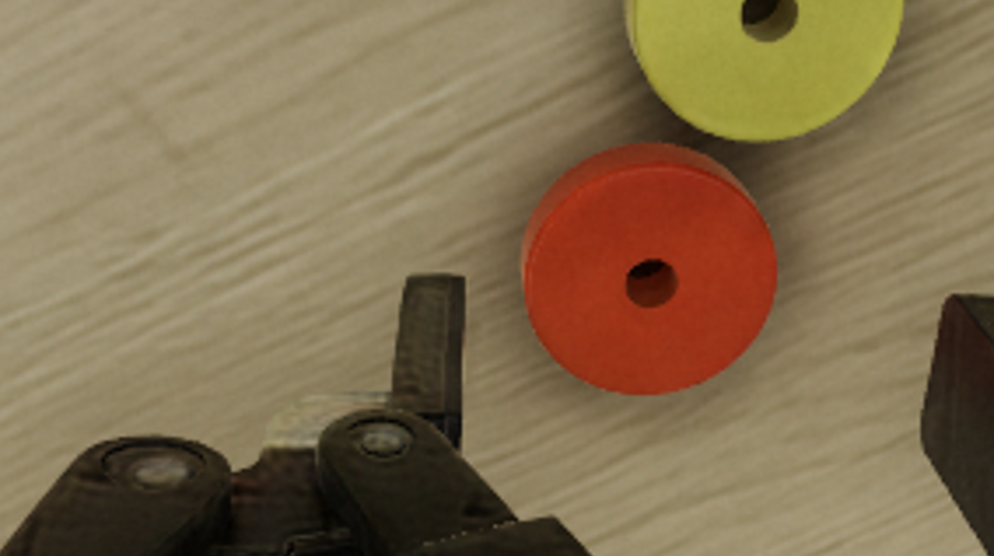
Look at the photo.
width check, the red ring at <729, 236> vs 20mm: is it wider yes
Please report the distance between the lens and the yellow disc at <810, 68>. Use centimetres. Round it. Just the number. 18
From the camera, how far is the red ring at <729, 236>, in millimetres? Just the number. 189
